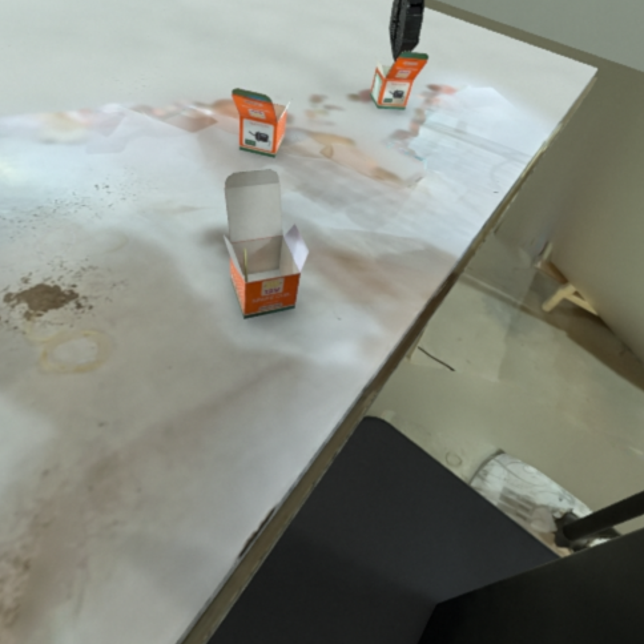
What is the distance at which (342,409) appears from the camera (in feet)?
1.125

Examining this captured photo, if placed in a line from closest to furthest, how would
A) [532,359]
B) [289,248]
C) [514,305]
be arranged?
[289,248]
[532,359]
[514,305]

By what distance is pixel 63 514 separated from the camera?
272 millimetres

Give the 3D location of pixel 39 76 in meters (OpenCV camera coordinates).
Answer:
(-0.399, -0.347, 0.579)

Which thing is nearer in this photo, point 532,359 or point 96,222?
point 96,222

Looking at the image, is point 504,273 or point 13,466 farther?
point 504,273

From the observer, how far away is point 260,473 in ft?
1.000

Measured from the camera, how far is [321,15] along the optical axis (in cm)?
91.5

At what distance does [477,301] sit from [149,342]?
4.983ft

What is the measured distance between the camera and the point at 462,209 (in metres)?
0.532

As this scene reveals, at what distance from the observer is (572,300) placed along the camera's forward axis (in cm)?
176.2

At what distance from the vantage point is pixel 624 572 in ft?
1.193

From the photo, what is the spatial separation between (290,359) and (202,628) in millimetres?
180

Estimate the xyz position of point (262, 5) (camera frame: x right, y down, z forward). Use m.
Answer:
(-0.131, -0.700, 0.898)

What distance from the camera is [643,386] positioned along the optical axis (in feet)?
5.061

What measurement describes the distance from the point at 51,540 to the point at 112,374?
0.364ft

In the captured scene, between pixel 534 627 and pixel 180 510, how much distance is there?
14.63 inches
